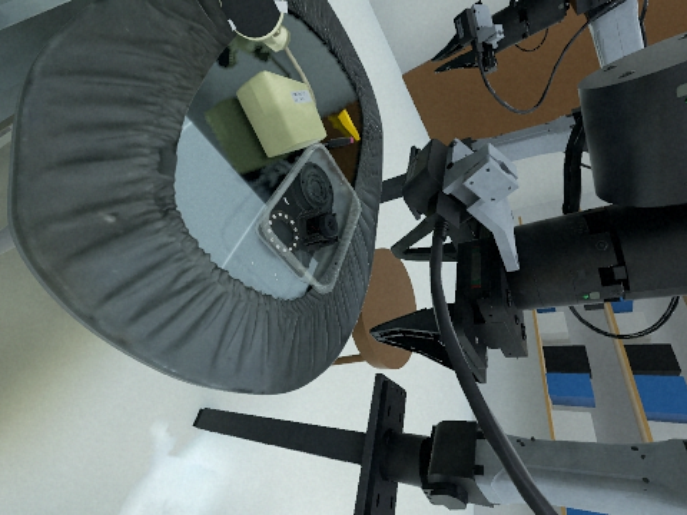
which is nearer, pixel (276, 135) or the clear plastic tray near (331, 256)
Pixel (276, 135).
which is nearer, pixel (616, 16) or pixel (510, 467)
Pixel (510, 467).
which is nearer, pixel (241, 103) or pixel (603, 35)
Pixel (241, 103).
